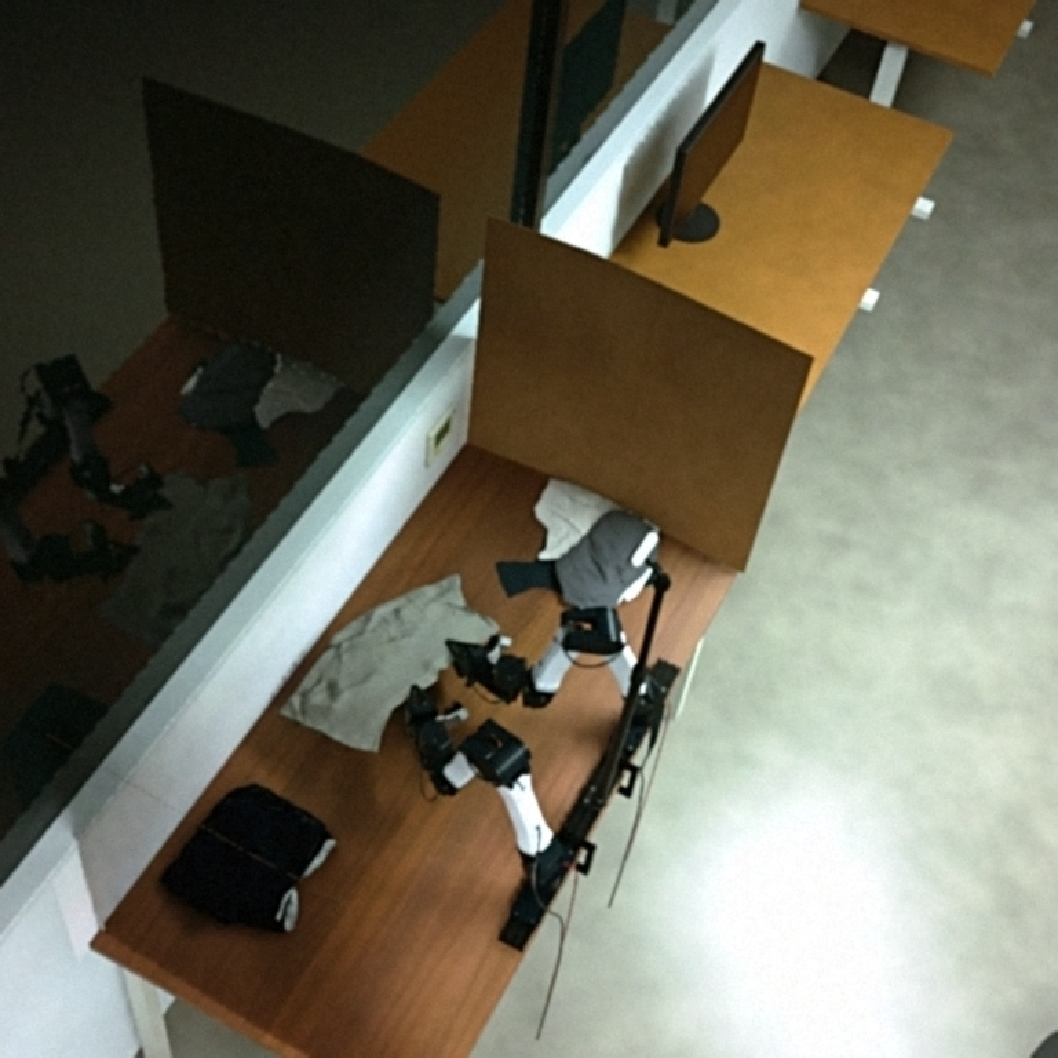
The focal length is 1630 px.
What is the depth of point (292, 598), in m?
3.63
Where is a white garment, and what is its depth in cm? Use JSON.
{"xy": [566, 511], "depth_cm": 419.8}
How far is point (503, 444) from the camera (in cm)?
428.1
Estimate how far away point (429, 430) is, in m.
4.01
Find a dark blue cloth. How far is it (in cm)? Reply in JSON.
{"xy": [537, 577], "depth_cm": 406.9}
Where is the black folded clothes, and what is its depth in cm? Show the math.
Pixel: (277, 825)
Endpoints: (216, 920), (286, 799)
Apparent size = √((286 - 216)² + (920 - 799)²) = 140 px
Physical size ≈ 30.1 cm
Depth = focal length · physical size / apparent size = 1630 · 30.1 / 140 = 350.4 cm
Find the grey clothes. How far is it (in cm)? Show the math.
Pixel: (357, 701)
Endpoints: (315, 732), (459, 590)
Apparent size = √((459 - 315)² + (732 - 590)²) = 202 px
Physical size ≈ 48.8 cm
Depth = focal length · physical size / apparent size = 1630 · 48.8 / 202 = 393.8 cm
